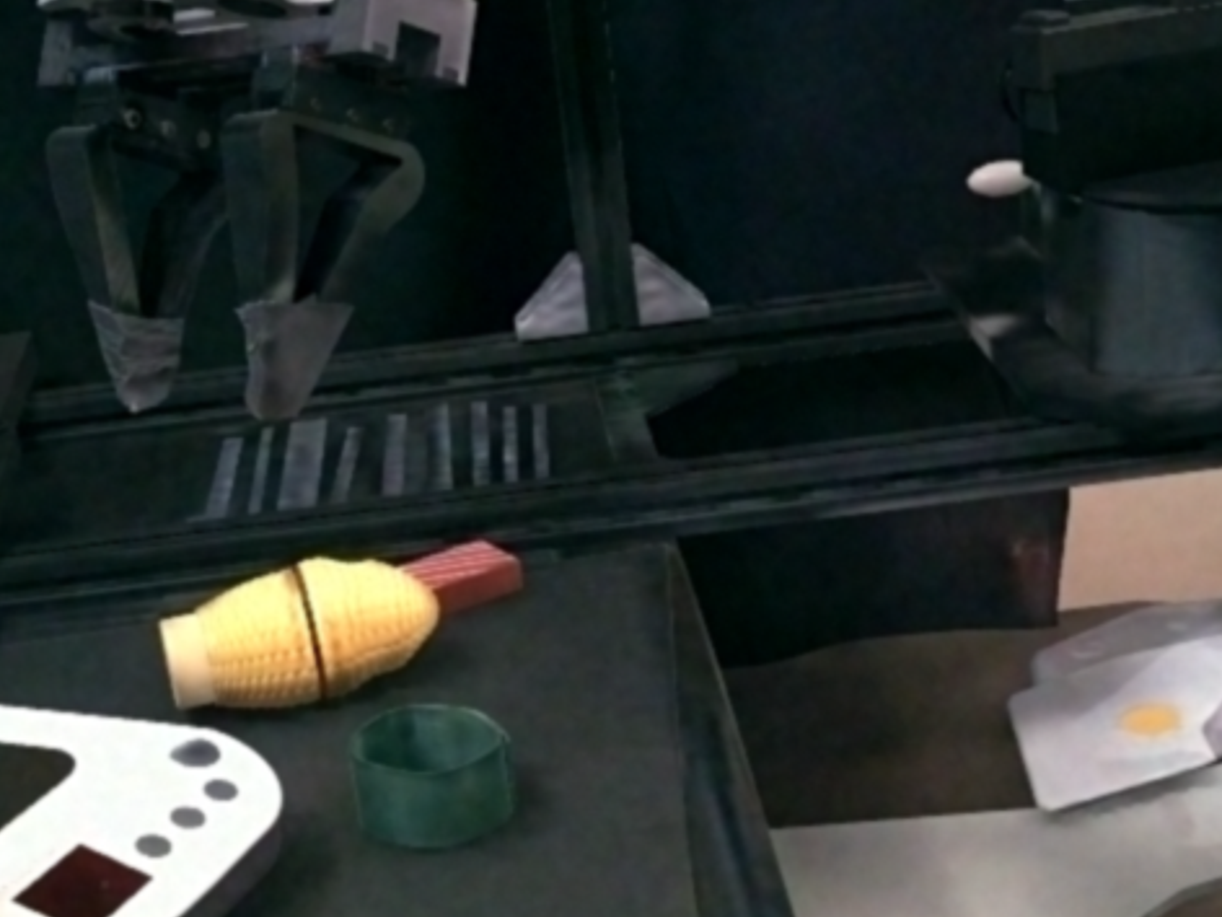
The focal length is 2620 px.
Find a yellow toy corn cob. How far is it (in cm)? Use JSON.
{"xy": [267, 638], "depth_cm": 73.9}
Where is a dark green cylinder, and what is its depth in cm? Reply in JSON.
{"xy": [425, 788], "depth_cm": 66.1}
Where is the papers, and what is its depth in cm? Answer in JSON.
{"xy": [1161, 713], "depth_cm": 99.8}
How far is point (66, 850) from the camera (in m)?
0.62
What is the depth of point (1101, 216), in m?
0.85
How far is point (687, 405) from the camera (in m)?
1.07
